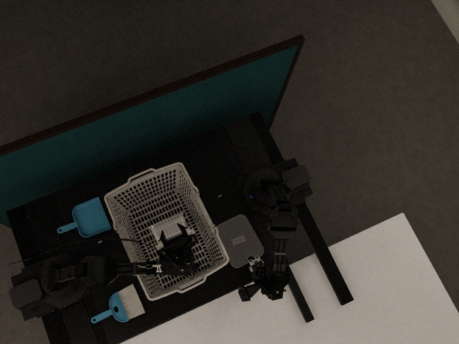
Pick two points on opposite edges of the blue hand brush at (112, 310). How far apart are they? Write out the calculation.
Physical span ≈ 20.4 cm
Endpoints: (91, 321), (139, 298)
Apparent span = √((139 - 91)² + (321 - 298)²) = 53 px
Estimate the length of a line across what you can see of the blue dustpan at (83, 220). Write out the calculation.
Physical span ≈ 20.1 cm
Endpoints: (57, 231), (104, 212)
Apparent span = √((104 - 57)² + (231 - 212)²) = 51 px
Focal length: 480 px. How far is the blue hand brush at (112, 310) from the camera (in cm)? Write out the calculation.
Distance = focal length · physical span / apparent span = 480 · 20.4 / 53 = 184.8 cm
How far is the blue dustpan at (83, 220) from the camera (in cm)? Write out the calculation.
Distance = focal length · physical span / apparent span = 480 · 20.1 / 51 = 189.2 cm
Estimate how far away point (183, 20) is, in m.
3.17
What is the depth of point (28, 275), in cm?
192.0
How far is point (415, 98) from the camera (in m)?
3.11
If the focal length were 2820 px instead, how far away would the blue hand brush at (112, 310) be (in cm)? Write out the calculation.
Distance = focal length · physical span / apparent span = 2820 · 20.4 / 53 = 1085.4 cm
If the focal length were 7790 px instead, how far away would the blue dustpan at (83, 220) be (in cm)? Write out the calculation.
Distance = focal length · physical span / apparent span = 7790 · 20.1 / 51 = 3070.2 cm
